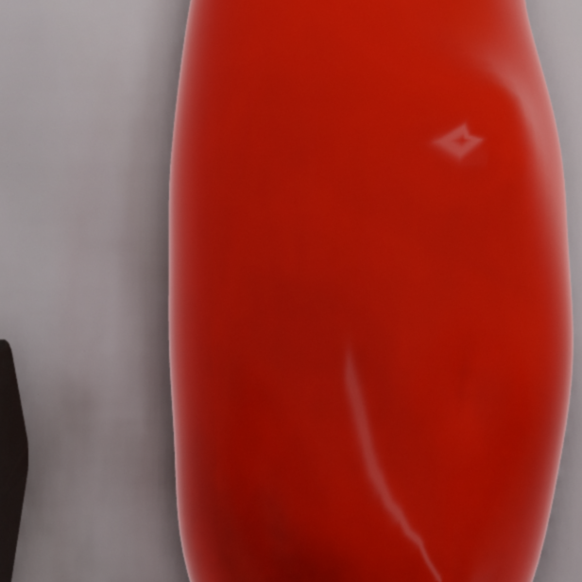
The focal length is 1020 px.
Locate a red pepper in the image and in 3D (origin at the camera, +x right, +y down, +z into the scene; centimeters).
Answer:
[300,255], at (0.1, -0.3, 9.7)

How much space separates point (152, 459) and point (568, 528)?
0.056 metres

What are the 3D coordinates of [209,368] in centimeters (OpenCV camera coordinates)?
(-0.8, 0.8, 10.1)

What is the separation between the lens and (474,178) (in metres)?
0.099

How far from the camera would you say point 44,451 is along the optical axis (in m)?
0.135

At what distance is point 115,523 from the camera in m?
0.133

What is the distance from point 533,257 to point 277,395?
29 millimetres

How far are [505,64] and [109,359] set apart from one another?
0.212 feet

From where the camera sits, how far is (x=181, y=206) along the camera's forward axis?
10.9cm

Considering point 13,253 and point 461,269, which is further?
point 13,253

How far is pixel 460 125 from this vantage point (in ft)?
0.325

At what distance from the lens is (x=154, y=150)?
5.68 inches

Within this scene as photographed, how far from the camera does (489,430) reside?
0.098 meters

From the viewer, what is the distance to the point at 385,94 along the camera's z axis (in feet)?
0.331

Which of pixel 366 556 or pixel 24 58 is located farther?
pixel 24 58

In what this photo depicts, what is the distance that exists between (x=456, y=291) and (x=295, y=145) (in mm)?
21

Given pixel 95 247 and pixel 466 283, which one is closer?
pixel 466 283

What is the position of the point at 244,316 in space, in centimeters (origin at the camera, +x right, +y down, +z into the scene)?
(-0.5, 0.3, 9.8)
